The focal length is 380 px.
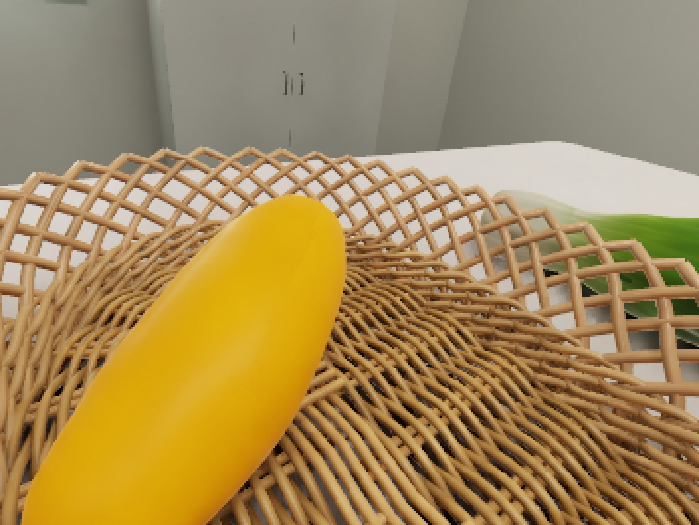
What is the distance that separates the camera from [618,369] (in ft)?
0.459

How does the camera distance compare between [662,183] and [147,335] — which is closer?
[147,335]

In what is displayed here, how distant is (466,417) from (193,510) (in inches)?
3.53

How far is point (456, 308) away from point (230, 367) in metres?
0.120

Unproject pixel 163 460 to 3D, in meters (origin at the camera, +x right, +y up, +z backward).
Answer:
(-0.036, -0.037, -0.073)

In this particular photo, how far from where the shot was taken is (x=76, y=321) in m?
0.147

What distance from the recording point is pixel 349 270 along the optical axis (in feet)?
0.666

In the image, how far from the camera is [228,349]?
8.6cm

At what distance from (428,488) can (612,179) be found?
18.98 inches

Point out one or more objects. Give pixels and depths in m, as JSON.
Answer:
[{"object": "yellow mango", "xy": [232, 367], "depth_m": 0.084}]

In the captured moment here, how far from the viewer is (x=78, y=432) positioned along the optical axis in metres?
0.076

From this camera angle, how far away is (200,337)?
8.6 centimetres

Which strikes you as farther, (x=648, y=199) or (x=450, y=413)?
(x=648, y=199)

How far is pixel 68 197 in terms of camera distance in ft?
0.858

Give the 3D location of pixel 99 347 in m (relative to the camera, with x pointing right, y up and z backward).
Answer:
(-0.091, -0.030, -0.136)

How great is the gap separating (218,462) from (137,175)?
147 mm

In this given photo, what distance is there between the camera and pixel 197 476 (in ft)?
0.246

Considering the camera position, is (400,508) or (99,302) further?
(99,302)
